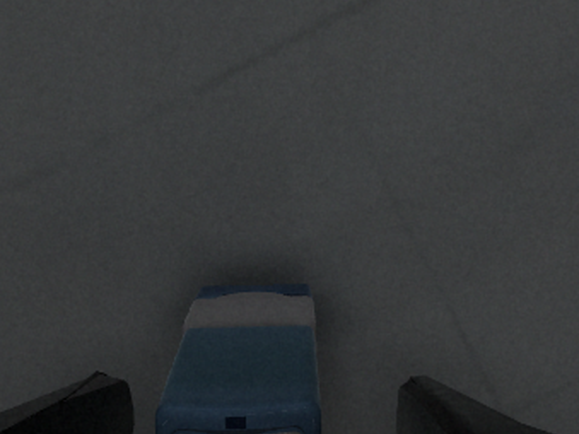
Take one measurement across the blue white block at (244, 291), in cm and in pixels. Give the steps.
Actual span: about 2.3 cm
Edge pixels: (198, 291), (310, 291)
Apparent span = 310 - 198 = 112 px
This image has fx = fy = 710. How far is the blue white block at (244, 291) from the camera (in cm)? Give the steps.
Distance from the camera = focal length * actual span / apparent span = 710 * 2.3 / 112 = 14.6 cm
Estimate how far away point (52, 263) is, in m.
0.15
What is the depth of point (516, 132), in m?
0.14
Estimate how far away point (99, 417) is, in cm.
10.2
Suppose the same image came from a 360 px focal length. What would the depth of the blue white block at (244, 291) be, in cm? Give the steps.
Distance from the camera = focal length * actual span / apparent span = 360 * 2.3 / 112 = 7.4 cm
